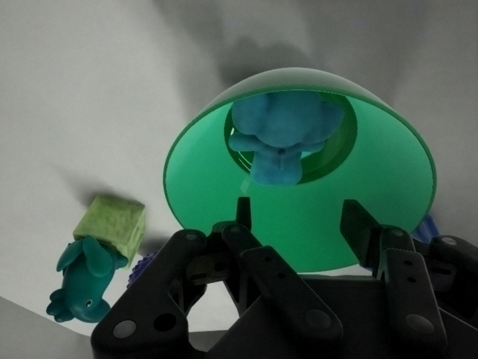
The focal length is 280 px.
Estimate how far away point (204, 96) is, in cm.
21.6
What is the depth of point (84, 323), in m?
0.645
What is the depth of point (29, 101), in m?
0.238
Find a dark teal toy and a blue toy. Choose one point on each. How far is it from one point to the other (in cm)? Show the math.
Dark teal toy: pixel (84, 267), depth ≈ 25.7 cm
Blue toy: pixel (293, 126), depth ≈ 17.6 cm
Difference across the image ≈ 21.0 cm
Depth difference = 25.7 − 17.6 = 8.1 cm
Distance = √(difference across the image² + depth difference²) = √(21.0² + 8.1²) = 22.5 cm
